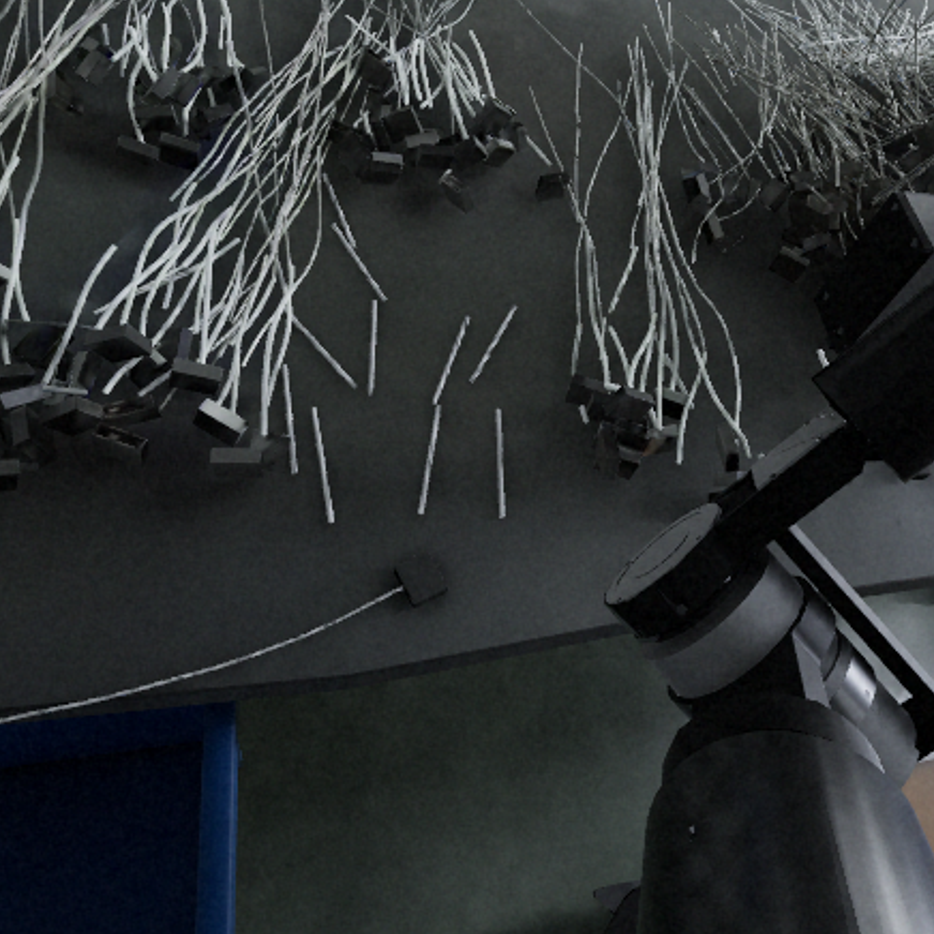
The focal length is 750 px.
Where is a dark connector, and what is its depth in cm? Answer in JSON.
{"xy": [425, 583], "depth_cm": 48.8}
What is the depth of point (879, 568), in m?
0.587
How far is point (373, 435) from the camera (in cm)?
54.9
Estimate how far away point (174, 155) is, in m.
0.628
